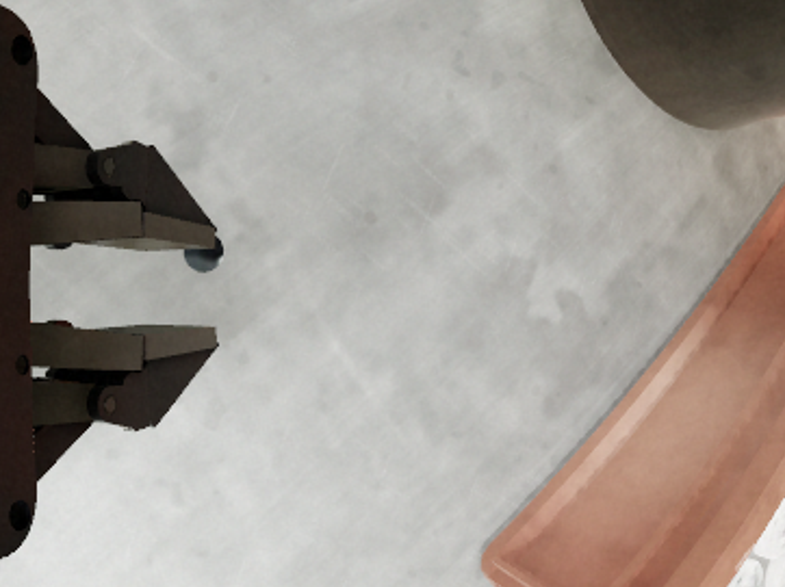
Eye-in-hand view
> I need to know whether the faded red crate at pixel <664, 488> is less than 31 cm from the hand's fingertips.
yes
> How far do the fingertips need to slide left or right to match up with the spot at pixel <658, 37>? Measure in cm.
right by 18 cm
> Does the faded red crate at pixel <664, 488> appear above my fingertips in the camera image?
no
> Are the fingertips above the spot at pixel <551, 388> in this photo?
yes
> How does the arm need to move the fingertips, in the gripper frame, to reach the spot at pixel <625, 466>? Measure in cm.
right by 16 cm, down by 9 cm and forward by 13 cm
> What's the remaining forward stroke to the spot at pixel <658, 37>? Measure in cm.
14 cm
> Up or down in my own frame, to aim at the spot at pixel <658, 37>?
up
